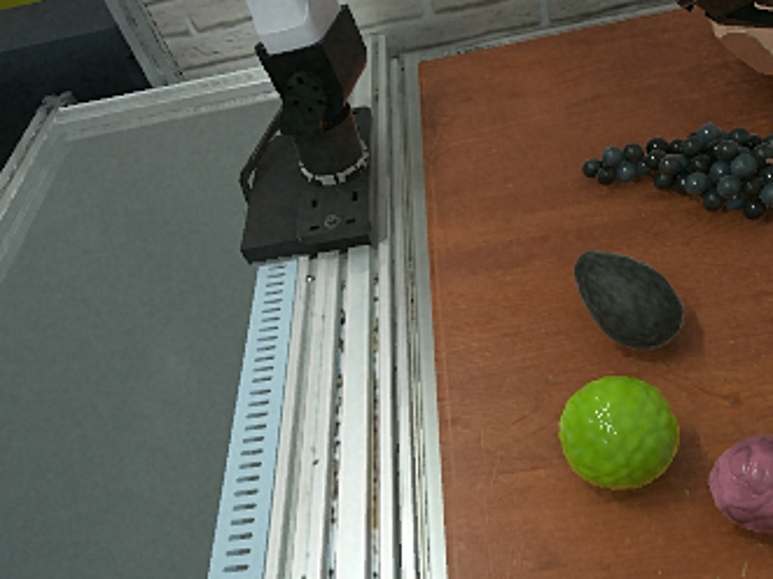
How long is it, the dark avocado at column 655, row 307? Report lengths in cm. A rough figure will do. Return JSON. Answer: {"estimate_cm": 9}
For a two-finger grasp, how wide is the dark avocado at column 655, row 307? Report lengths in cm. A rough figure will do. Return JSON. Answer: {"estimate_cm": 6}
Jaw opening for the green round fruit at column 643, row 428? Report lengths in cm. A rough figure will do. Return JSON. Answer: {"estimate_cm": 7}
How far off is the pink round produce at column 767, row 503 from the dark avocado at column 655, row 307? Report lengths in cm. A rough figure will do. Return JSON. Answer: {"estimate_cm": 15}
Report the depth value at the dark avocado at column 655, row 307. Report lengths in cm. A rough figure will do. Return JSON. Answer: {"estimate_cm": 45}
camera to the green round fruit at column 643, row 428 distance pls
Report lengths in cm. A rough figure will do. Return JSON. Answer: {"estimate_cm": 38}
